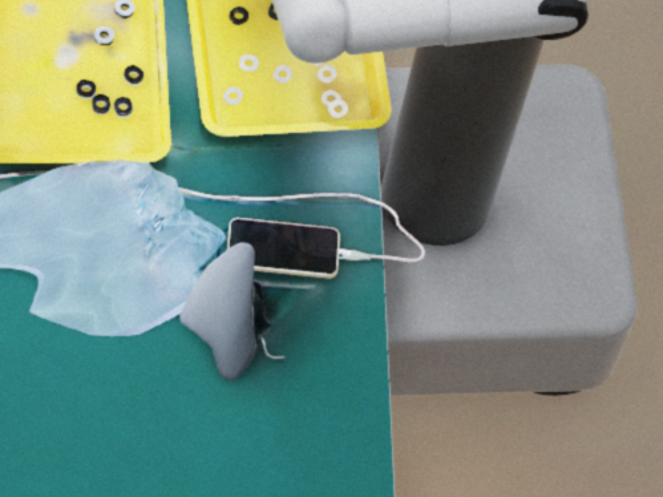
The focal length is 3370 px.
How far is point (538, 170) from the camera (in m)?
5.157
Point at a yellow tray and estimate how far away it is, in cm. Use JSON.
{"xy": [31, 75], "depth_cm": 463.1}
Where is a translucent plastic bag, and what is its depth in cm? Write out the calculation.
Position in the image: (112, 250)
Opposite edges: (8, 188), (187, 296)
Apparent size = √((187 − 8)² + (296 − 188)²) = 209 px
True size ≈ 28.3 cm
Distance from the camera = focal length × true size ÷ apparent size = 3370 × 28.3 ÷ 209 = 456.3 cm
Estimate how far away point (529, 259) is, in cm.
508.1
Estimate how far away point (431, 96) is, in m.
4.762
